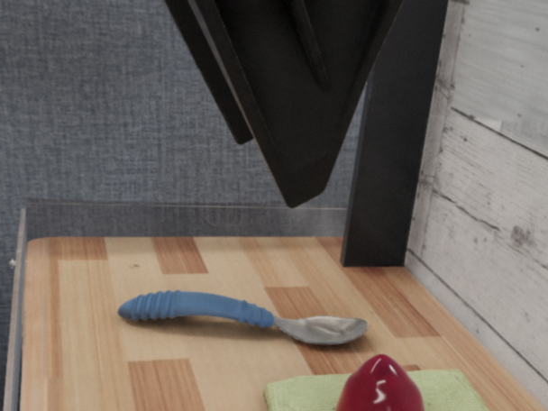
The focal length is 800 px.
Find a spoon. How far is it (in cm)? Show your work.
Position in the image: (237, 308)
Endpoints: (127, 301), (364, 331)
Size in pixels = sqrt((364 - 127)**2 + (331 - 301)**2) = 239 px
True size ~ 13.2 cm
Depth = focal length * true size / size in pixels = 800 * 13.2 / 239 = 44.2 cm
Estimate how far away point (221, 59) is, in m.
0.20
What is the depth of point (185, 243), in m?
0.56
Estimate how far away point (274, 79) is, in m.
0.22
